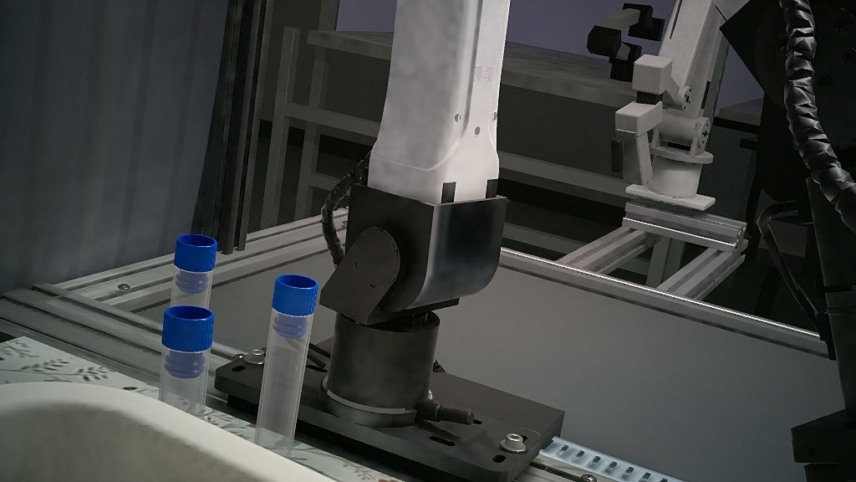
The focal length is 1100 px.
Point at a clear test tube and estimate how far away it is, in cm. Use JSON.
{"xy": [282, 389], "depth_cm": 40.0}
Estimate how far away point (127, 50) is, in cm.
85.1
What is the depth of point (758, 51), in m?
0.464
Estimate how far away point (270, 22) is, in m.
0.971
